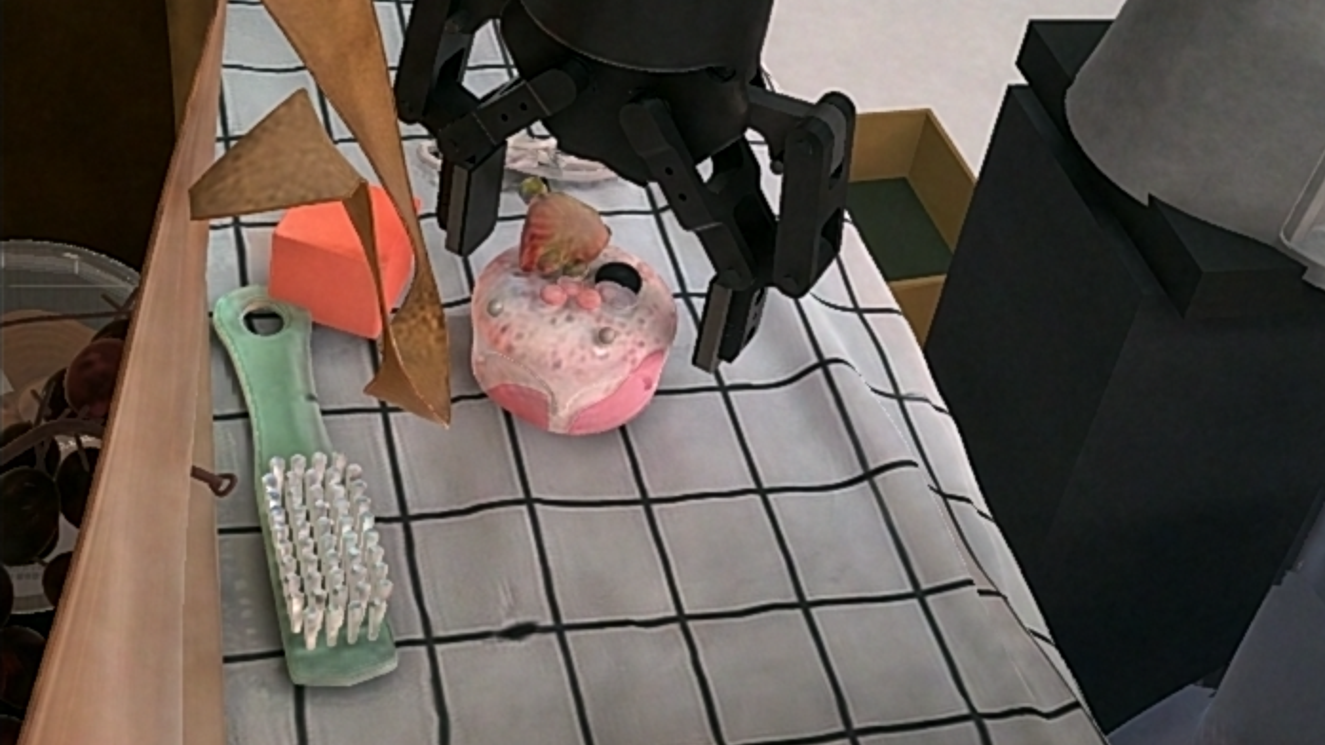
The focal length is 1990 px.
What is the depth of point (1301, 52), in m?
0.732
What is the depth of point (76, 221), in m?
0.636
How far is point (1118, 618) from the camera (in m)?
0.903
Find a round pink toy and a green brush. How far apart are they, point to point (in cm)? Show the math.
Round pink toy: at (571, 371), depth ≈ 62.5 cm
Green brush: at (350, 603), depth ≈ 54.8 cm
Offset in the image plane ≈ 8.0 cm
Depth offset = 62.5 - 54.8 = 7.7 cm
Total distance = √(offset in the image plane² + depth offset²) = √(8.0² + 7.7²) = 11.1 cm
